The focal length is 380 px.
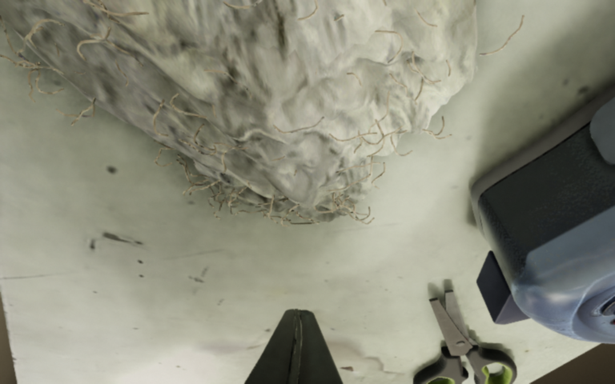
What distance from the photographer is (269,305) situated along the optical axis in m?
0.222

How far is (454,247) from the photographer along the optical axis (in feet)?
0.628

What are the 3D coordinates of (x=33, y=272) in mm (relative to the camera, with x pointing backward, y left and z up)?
(-200, 146, -43)

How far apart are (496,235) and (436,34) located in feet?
0.265

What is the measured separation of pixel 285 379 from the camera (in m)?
0.064

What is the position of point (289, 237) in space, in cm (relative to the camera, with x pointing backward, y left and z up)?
(-18.5, 0.9, -2.2)

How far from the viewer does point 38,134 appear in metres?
0.145

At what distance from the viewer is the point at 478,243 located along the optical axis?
0.190m

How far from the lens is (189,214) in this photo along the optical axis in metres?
0.174

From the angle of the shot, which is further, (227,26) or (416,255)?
(416,255)

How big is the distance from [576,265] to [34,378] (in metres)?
0.352

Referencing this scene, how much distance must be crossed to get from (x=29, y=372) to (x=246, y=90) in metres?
0.300

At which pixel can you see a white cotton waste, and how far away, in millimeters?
[273,106], 107 millimeters

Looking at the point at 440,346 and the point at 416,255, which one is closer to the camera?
the point at 416,255

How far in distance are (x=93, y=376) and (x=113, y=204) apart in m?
0.187

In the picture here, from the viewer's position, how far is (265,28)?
0.327ft

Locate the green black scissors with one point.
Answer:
(459, 346)

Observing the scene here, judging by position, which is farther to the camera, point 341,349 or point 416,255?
point 341,349

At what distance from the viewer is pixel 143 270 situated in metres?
0.200
